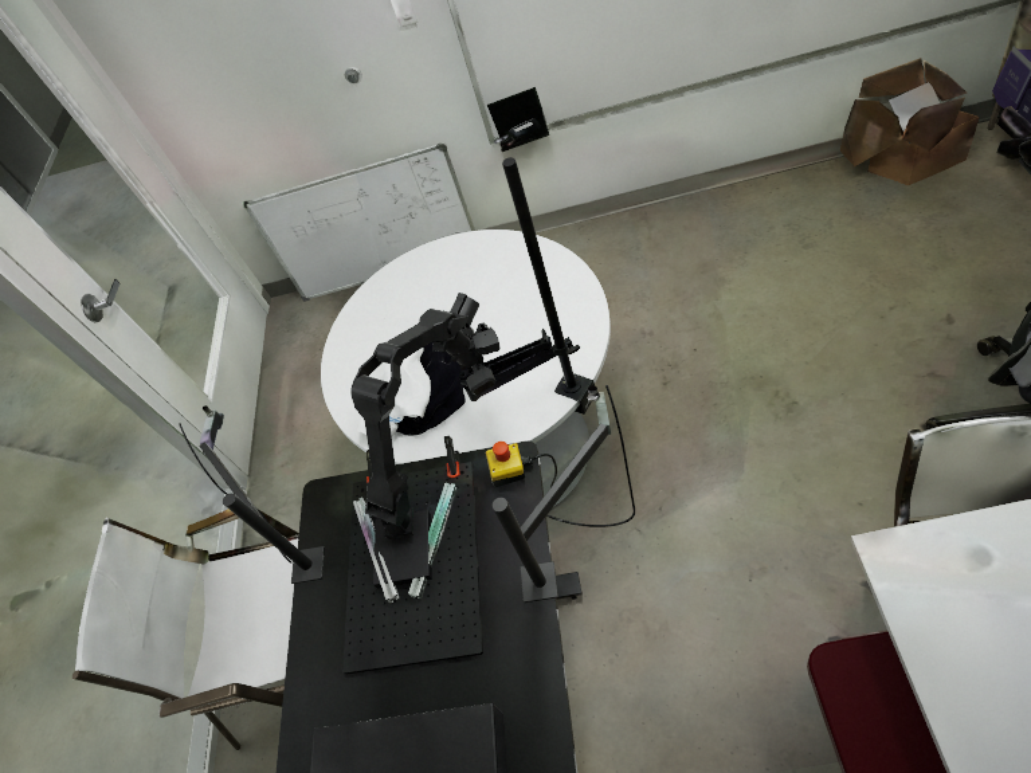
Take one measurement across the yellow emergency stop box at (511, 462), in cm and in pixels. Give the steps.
Actual span ≈ 10.8 cm
Edge pixels: (488, 469), (531, 457)
Apparent span = √((531 − 488)² + (469 − 457)²) = 45 px
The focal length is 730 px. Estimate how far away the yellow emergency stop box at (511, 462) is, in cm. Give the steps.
Depth = focal length × actual span / apparent span = 730 × 10.8 / 45 = 175.2 cm
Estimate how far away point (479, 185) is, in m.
3.20
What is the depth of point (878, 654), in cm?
156.8
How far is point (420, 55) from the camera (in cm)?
270.4
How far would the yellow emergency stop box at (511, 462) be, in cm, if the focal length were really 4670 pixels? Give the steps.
Depth = focal length × actual span / apparent span = 4670 × 10.8 / 45 = 1120.8 cm
